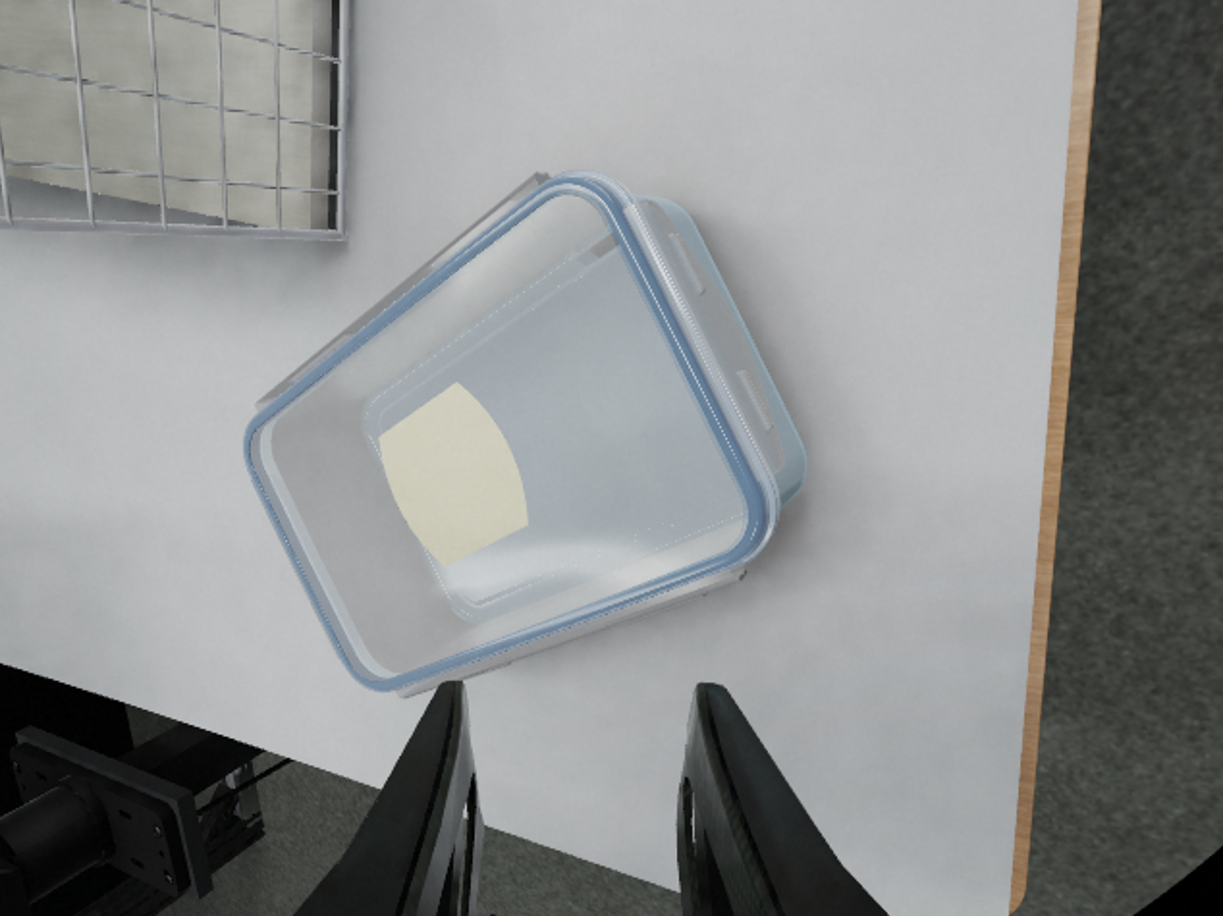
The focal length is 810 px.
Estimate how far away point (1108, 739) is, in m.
0.83
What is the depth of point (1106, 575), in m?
0.79
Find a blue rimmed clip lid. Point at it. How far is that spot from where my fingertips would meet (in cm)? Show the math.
Where the fingertips would meet: at (575, 718), depth ~ 11.5 cm
Blue rimmed clip lid: at (454, 442), depth ~ 26.3 cm
Forward = object depth - fingertip depth = 26.3 - 11.5 = 14.8 cm
Right of the fingertips ~ -3.5 cm
Down from the fingertips ~ -5.0 cm
Straight-line distance = sqrt(forward**2 + right**2 + down**2) = sqrt(14.8**2 + (-3.5)**2 + (-5.0)**2) = 16.0 cm
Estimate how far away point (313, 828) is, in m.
1.62
